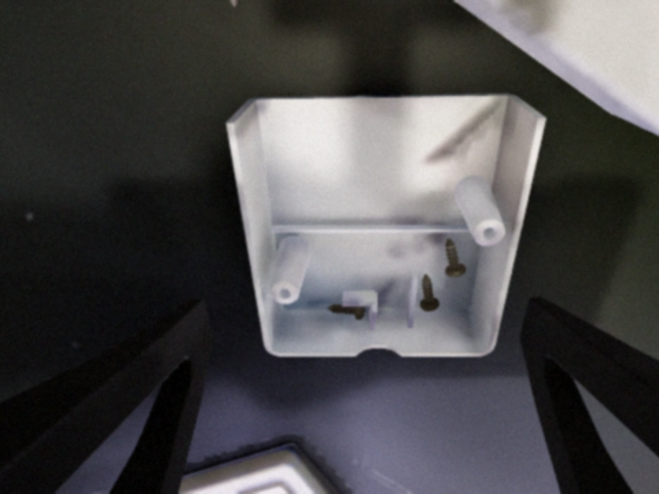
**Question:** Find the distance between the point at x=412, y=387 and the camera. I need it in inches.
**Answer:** It's roughly 5.9 inches from the lens.

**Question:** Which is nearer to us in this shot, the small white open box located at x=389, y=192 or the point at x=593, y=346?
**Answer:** I'd say the point at x=593, y=346.

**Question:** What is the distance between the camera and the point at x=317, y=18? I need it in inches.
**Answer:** Looks like 3.6 inches.

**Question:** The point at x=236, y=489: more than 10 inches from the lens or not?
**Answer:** no

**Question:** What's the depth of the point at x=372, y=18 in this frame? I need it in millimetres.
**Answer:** Estimated at 90 millimetres.

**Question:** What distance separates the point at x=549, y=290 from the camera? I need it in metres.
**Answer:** It's about 0.124 metres away.

